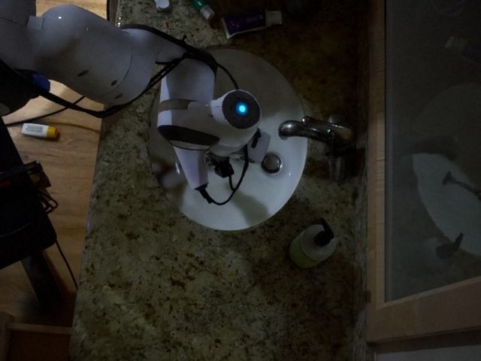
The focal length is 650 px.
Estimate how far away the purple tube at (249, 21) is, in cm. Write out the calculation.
Physical span ~ 11.1 cm
Edge pixels: (224, 29), (271, 15)
Apparent span = sqrt((271 - 224)**2 + (29 - 15)**2) = 49 px
Distance from the camera = focal length * physical span / apparent span = 650 * 11.1 / 49 = 147.2 cm
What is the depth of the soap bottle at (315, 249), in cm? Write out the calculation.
Physical span ~ 6.3 cm
Edge pixels: (302, 232), (323, 259)
Apparent span = sqrt((323 - 302)**2 + (259 - 232)**2) = 34 px
Distance from the camera = focal length * physical span / apparent span = 650 * 6.3 / 34 = 120.4 cm
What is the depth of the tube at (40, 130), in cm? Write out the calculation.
Physical span ~ 11.9 cm
Edge pixels: (22, 128), (57, 133)
Apparent span = sqrt((57 - 22)**2 + (133 - 128)**2) = 35 px
Distance from the camera = focal length * physical span / apparent span = 650 * 11.9 / 35 = 221.0 cm
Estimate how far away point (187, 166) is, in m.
1.247
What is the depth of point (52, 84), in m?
2.229
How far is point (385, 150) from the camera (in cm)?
126.7
